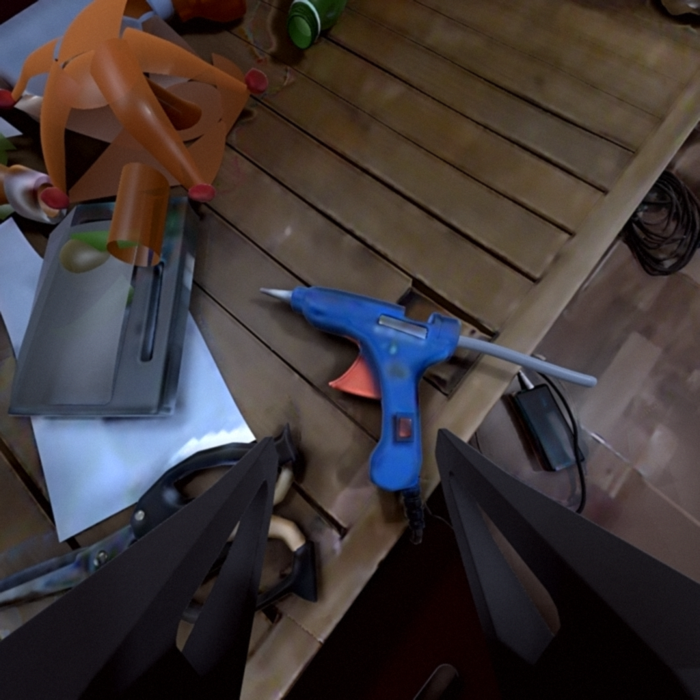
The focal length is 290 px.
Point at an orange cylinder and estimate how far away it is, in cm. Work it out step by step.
Position in the image: (145, 227)
Edge pixels: (130, 264), (150, 166)
Size in the image = sqrt((150 - 130)**2 + (264 - 166)**2) = 100 px
True size ~ 6.2 cm
Depth = focal length * true size / size in the image = 290 * 6.2 / 100 = 18.0 cm
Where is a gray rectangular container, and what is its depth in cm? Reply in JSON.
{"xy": [83, 346], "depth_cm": 16.6}
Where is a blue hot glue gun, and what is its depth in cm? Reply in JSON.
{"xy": [358, 317], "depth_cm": 16.5}
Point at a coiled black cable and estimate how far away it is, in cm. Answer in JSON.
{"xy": [691, 204], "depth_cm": 60.9}
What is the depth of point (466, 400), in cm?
18.0
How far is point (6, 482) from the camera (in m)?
0.170
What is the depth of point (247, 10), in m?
0.295
